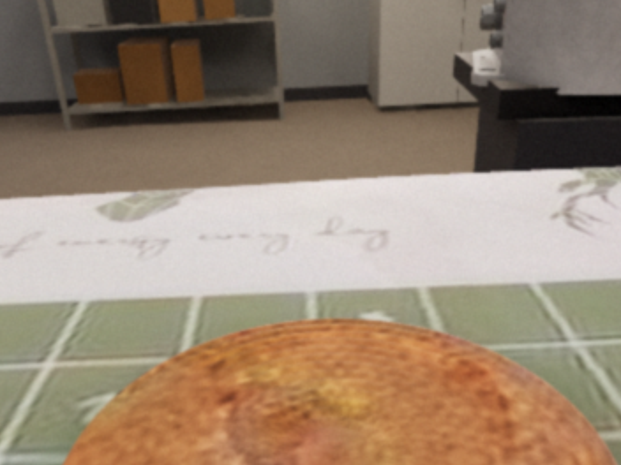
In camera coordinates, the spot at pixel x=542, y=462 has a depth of 16.9 centimetres.
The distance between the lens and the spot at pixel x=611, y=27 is 51.7 centimetres.
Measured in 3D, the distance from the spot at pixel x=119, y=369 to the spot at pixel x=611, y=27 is 46.8 centimetres.
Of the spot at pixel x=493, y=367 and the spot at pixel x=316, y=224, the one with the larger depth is the spot at pixel x=316, y=224.
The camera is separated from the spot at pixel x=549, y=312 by 25.3 centimetres.
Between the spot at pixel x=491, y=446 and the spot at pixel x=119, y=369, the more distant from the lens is the spot at pixel x=119, y=369.
